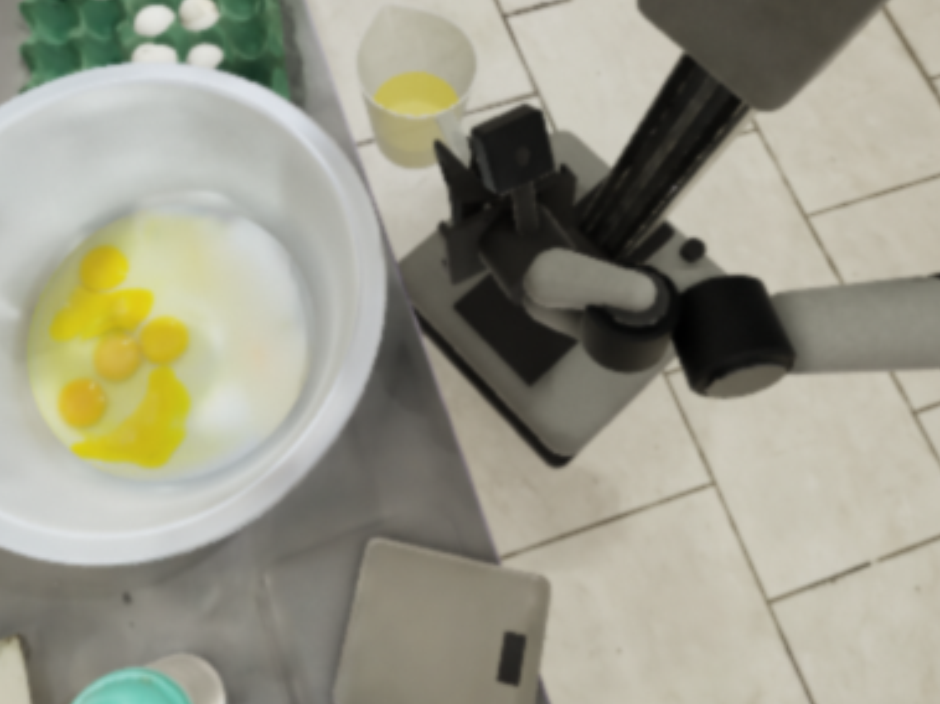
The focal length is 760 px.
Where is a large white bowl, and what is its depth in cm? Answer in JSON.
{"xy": [224, 318], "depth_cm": 72.9}
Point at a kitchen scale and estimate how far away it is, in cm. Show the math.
Location: (447, 653)
Edge pixels: (350, 622), (540, 667)
Span in the image = √((540 - 350)² + (667 - 622)²) = 195 px
Actual span ≈ 16.3 cm
Depth = focal length · actual span / span in the image = 760 · 16.3 / 195 = 63.5 cm
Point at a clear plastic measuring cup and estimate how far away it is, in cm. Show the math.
Location: (432, 55)
Edge pixels: (416, 7), (416, 168)
Span in the image = 168 - 7 = 161 px
Actual span ≈ 12.9 cm
Depth = focal length · actual span / span in the image = 760 · 12.9 / 161 = 60.9 cm
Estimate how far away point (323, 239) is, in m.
0.683
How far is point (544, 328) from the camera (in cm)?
135.6
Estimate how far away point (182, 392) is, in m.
0.707
